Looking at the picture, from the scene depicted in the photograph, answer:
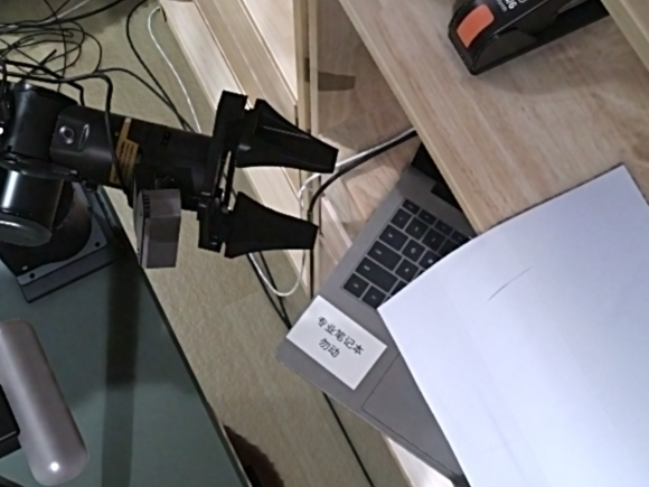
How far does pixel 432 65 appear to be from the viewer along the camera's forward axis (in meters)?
0.831

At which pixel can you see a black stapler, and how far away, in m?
(495,40), 0.791 m

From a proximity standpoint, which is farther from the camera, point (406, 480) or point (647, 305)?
point (406, 480)

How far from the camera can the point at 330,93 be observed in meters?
1.106

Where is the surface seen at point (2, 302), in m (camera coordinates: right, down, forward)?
(-0.315, 0.058, 1.140)

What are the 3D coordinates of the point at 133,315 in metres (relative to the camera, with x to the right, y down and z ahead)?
(-0.186, 0.070, 1.137)

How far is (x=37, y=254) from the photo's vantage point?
110.7 cm

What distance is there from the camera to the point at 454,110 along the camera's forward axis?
0.821 metres

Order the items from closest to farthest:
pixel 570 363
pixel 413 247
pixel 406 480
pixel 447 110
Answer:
pixel 570 363 → pixel 447 110 → pixel 413 247 → pixel 406 480

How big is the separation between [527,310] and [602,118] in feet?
0.493

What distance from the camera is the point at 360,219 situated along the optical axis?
1.191m

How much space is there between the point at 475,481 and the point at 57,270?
51.3cm

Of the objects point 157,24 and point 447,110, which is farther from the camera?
point 157,24

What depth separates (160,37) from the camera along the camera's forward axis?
2.089 meters

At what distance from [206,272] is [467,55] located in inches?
46.84

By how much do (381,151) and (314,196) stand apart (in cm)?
8.0

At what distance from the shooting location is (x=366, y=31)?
840 millimetres

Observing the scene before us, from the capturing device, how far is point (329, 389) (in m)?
1.091
